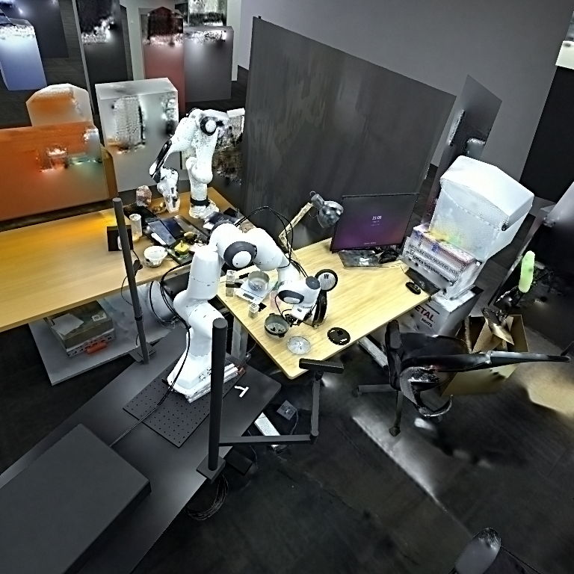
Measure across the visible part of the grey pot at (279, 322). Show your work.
Actual size ≈ 13.7 cm
Edges: (276, 313), (276, 339)
Size in pixels = 339 - 313 = 26 px
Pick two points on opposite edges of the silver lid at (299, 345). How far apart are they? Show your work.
Actual size ≈ 11.9 cm
Edges: (287, 345), (310, 345)
Size in pixels = 310 - 287 = 23 px
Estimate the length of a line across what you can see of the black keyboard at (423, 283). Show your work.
Actual size ≈ 23.0 cm
Edges: (406, 271), (435, 292)
Size in pixels = √((435 - 406)² + (292 - 271)²) = 36 px
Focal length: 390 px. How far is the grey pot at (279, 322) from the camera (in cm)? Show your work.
Depth = focal length × actual size / size in pixels = 390 × 13.7 / 26 = 205.5 cm
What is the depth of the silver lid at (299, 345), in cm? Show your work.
Depth = focal length × actual size / size in pixels = 390 × 11.9 / 23 = 201.8 cm
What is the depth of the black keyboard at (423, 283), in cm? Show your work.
Depth = focal length × actual size / size in pixels = 390 × 23.0 / 36 = 249.2 cm
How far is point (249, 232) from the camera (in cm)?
143.7
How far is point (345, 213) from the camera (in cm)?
224.1
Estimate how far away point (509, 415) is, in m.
2.782
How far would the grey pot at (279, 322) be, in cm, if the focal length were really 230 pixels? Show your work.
Depth = focal length × actual size / size in pixels = 230 × 13.7 / 26 = 121.2 cm
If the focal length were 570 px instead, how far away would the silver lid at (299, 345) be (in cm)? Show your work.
Depth = focal length × actual size / size in pixels = 570 × 11.9 / 23 = 294.9 cm
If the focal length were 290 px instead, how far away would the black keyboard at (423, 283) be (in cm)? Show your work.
Depth = focal length × actual size / size in pixels = 290 × 23.0 / 36 = 185.3 cm
